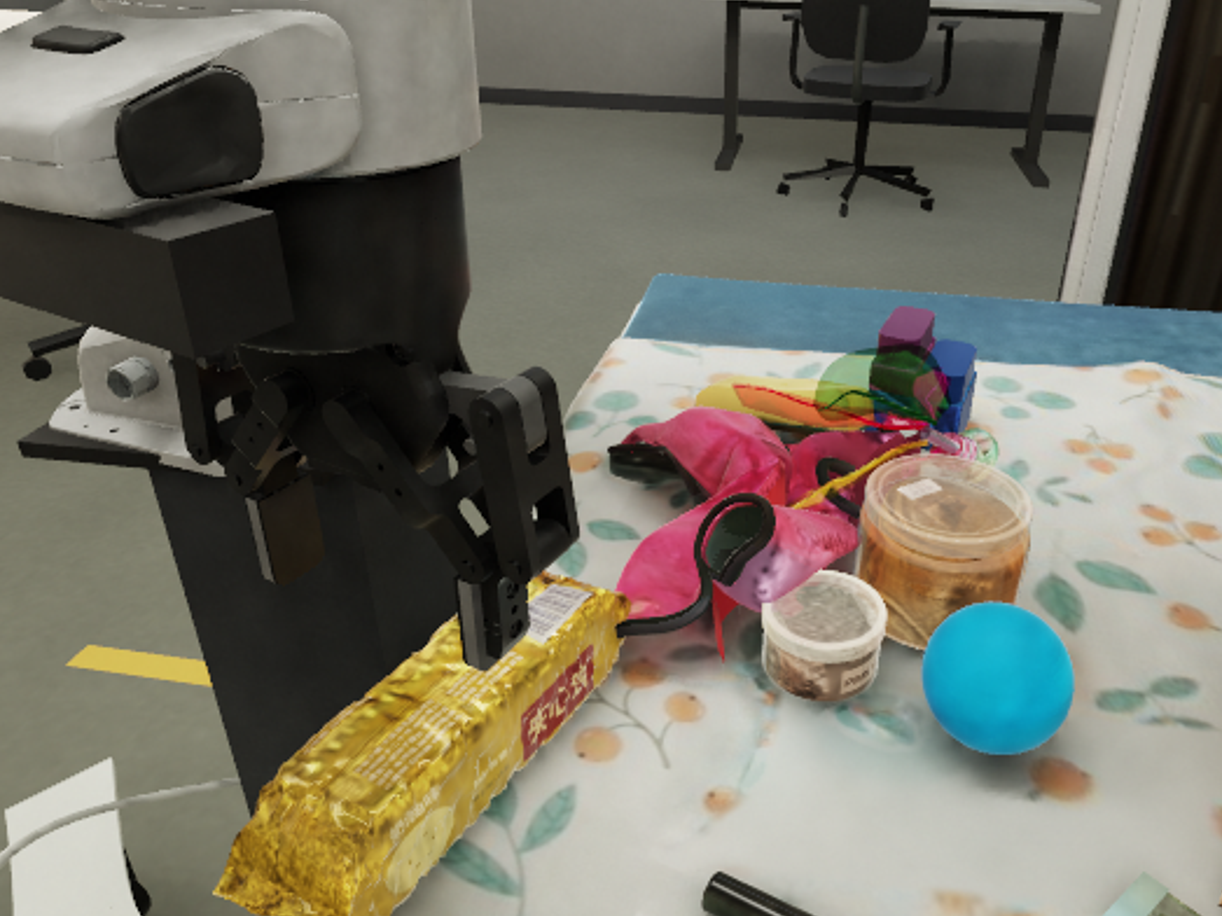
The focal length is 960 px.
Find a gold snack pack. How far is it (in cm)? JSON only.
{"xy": [417, 746], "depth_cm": 34.9}
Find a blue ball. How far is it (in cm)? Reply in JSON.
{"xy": [991, 653], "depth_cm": 38.9}
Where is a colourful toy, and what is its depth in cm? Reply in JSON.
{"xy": [861, 389], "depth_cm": 51.4}
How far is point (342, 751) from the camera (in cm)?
34.6
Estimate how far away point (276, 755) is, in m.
0.740
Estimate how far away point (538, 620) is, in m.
0.412
